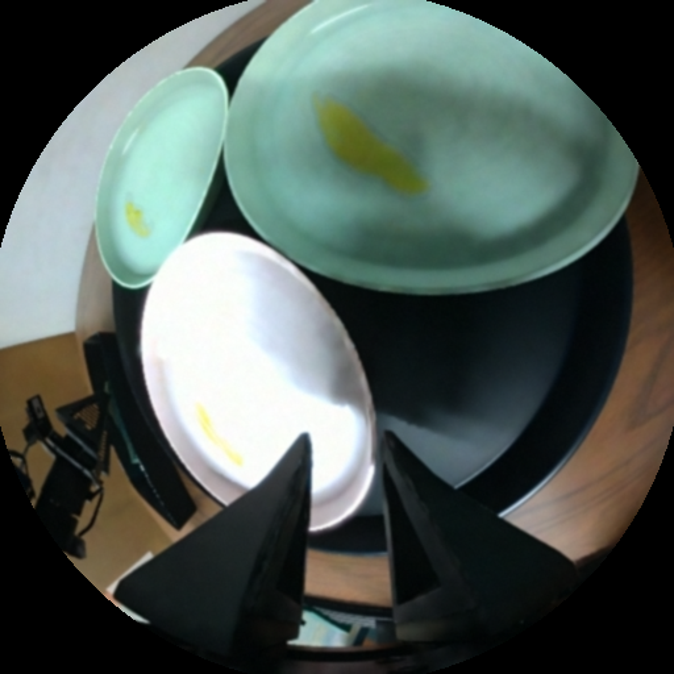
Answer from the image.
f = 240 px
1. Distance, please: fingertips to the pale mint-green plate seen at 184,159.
around 20.3 cm
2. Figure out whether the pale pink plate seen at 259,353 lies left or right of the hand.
left
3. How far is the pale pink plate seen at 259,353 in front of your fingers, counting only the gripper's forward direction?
around 4.3 cm
